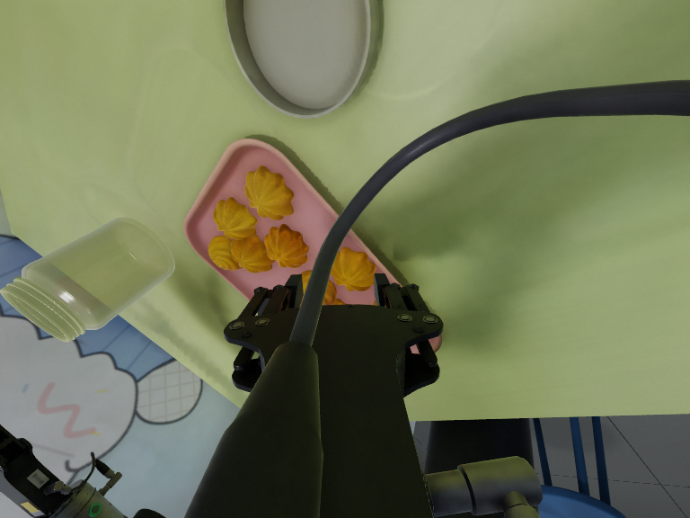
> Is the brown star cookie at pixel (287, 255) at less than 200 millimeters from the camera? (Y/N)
N
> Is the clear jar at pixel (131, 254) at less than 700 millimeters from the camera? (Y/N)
Y
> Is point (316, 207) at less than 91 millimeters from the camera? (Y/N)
N
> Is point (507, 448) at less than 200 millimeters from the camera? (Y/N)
N
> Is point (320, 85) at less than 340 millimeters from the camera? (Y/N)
Y
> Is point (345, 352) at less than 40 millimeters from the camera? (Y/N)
N
